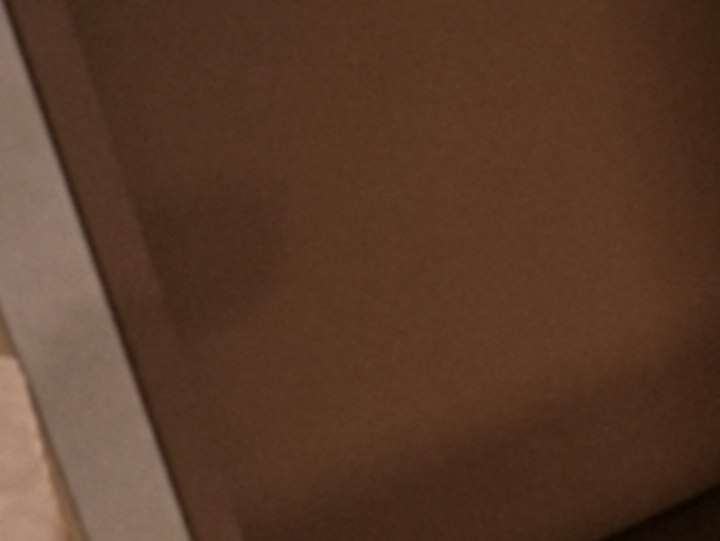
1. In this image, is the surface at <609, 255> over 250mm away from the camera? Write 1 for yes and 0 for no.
1
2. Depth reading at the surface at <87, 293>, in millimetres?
Looks like 277mm.
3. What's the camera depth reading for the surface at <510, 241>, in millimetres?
Roughly 421mm from the viewpoint.
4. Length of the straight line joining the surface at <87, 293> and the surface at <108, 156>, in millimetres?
Straight line: 25mm.
